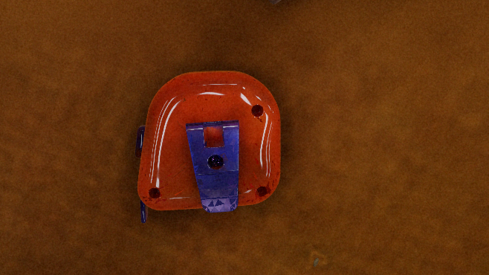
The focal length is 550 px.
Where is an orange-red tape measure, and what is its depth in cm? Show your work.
Pixel: (198, 147)
Endpoints: (134, 151), (280, 134)
Size in pixels = sqrt((280 - 134)**2 + (151 - 134)**2) = 147 px
Real size ~ 5.8 cm
Depth = focal length * real size / size in pixels = 550 * 5.8 / 147 = 21.7 cm
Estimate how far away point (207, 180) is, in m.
0.201
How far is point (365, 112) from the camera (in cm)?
23.5
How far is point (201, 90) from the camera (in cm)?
20.0
